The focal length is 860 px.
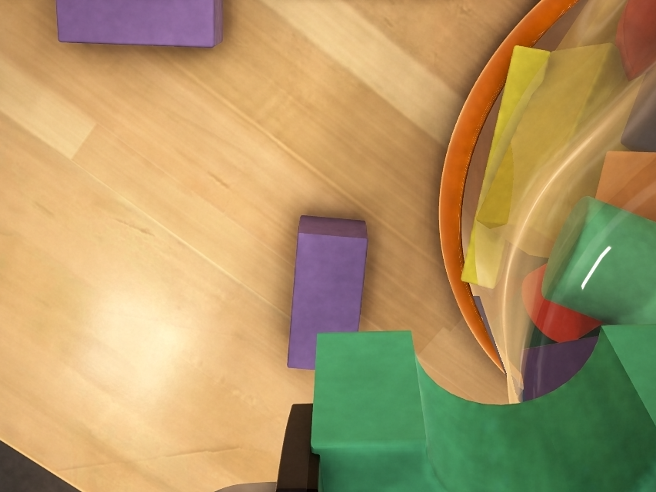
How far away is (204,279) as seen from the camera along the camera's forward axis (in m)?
0.486

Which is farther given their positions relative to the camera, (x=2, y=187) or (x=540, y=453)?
(x=2, y=187)

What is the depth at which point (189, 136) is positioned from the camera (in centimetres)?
46.2

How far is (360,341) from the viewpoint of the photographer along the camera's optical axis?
16.4 cm

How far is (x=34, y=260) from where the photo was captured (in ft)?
1.587

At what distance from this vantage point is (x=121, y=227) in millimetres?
477

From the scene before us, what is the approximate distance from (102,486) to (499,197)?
308 mm

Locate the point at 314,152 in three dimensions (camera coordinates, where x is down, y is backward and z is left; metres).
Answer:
(-0.051, -0.464, 0.007)

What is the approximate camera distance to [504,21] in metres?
0.443

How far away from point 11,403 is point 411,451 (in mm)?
431

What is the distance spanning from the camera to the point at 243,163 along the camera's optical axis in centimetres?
46.6

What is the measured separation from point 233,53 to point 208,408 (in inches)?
8.20

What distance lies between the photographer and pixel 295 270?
1.470 feet

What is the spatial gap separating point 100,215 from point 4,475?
1.376 m

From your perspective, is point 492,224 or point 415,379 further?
point 492,224

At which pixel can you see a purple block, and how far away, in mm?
[322,244], 444 mm

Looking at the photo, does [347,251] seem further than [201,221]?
No

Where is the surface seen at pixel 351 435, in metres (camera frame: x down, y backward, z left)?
(0.030, -0.137, -0.004)
